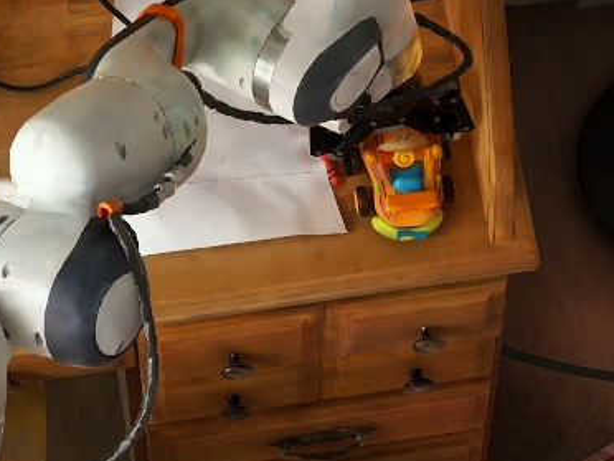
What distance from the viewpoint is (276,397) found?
4.079m

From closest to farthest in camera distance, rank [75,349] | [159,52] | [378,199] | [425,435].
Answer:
[75,349], [159,52], [378,199], [425,435]

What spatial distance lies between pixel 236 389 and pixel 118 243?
2.684ft

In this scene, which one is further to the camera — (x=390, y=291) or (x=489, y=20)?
(x=390, y=291)

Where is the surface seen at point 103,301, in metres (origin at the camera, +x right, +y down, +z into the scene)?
(-0.159, 0.055, 3.213)

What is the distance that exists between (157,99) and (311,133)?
433mm

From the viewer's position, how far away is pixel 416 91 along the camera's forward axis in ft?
11.839

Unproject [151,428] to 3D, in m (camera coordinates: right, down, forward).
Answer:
(-0.156, 0.198, 4.130)

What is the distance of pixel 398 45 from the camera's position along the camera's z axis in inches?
141.97

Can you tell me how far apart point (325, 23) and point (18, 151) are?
1.168 ft

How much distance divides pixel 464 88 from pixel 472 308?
251 millimetres

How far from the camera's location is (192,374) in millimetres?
3943

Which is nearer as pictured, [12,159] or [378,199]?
[12,159]

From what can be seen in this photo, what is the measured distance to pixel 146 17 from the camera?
3500 millimetres

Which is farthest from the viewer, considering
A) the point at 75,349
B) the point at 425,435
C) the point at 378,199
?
the point at 425,435

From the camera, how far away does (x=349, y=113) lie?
3.596m

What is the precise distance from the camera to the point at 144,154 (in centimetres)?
329.7

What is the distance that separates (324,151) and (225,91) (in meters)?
0.152

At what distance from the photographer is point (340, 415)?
13.640 feet

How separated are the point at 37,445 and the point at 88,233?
37.34 inches

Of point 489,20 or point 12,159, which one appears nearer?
point 12,159

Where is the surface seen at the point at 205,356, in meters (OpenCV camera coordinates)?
(-0.096, 0.119, 3.904)

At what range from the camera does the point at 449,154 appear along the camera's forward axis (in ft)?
12.450
